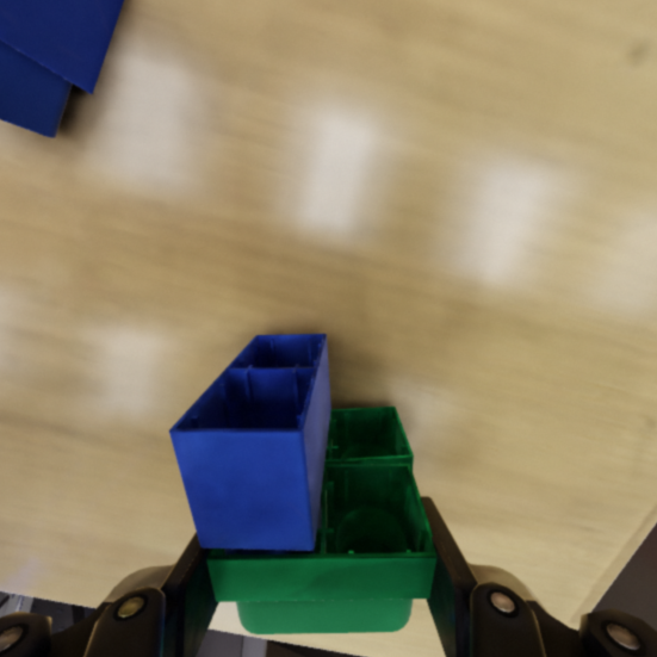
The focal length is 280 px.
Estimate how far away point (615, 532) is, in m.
0.16
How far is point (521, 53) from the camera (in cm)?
10.1
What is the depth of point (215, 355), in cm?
13.3
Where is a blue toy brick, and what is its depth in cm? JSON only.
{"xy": [261, 408], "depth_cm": 9.8}
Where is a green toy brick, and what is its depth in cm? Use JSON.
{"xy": [281, 592], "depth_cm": 8.0}
